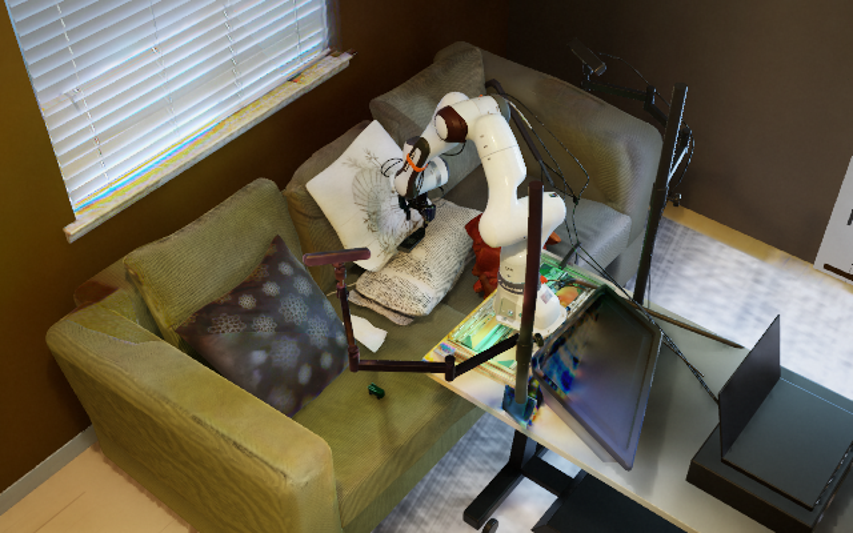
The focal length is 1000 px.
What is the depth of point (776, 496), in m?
2.428
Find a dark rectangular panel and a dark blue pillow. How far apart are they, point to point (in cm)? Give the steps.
Dark rectangular panel: at (608, 337), depth ≈ 270.6 cm
Dark blue pillow: at (281, 312), depth ≈ 310.0 cm
Offset in the image plane ≈ 94.3 cm
Depth offset = 310.0 - 270.6 = 39.4 cm
Distance = √(offset in the image plane² + depth offset²) = √(94.3² + 39.4²) = 102.2 cm
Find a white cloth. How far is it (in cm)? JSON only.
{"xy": [377, 336], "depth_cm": 336.3}
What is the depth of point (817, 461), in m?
2.479
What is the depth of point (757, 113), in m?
4.103
